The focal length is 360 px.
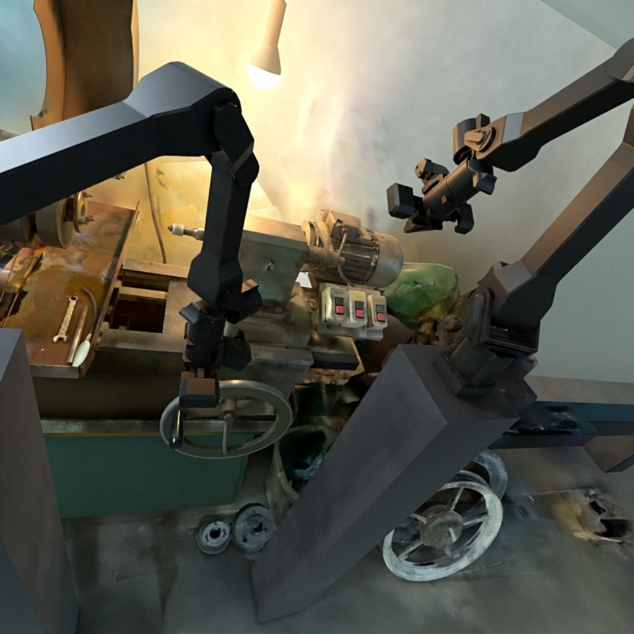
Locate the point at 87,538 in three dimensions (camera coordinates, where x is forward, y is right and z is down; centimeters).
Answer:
(106.8, -67.8, 65.4)

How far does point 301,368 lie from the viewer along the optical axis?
848 mm

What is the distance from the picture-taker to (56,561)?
23.76 inches

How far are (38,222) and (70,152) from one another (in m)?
0.430

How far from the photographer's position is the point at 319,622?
1102 millimetres

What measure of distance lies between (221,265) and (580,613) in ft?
6.256

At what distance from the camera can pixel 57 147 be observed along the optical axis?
0.865ft

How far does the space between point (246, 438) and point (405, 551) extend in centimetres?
72.0

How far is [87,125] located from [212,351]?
380 mm

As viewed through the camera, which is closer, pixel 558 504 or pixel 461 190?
pixel 461 190

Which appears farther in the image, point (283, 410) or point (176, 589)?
point (176, 589)

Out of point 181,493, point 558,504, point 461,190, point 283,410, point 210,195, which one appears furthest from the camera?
point 558,504

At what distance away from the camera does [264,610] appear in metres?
1.006

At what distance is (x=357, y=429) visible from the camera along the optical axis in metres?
0.640

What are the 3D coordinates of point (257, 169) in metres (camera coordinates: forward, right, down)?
(0.432, -0.071, -0.176)

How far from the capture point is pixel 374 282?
101.9 centimetres

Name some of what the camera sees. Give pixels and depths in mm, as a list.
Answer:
- small grey metal disc (202, 535): 1160 mm
- large silver handwheel (173, 426): 678 mm
- large grey spoked wheel (439, 535): 1225 mm

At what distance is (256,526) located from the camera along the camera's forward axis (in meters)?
1.226
